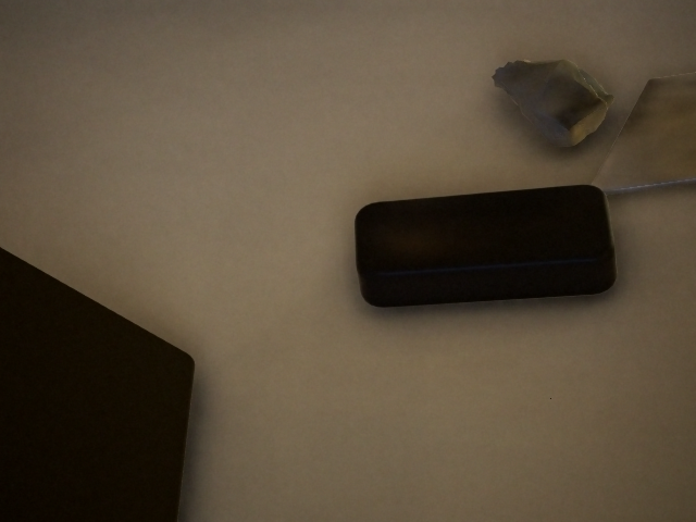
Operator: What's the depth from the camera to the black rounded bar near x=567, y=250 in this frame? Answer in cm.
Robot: Around 80.8 cm.
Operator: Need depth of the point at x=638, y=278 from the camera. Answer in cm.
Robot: Around 81.9 cm.
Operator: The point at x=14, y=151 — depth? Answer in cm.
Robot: Around 91.7 cm.
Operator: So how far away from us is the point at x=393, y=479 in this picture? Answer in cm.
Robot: Around 76.5 cm.
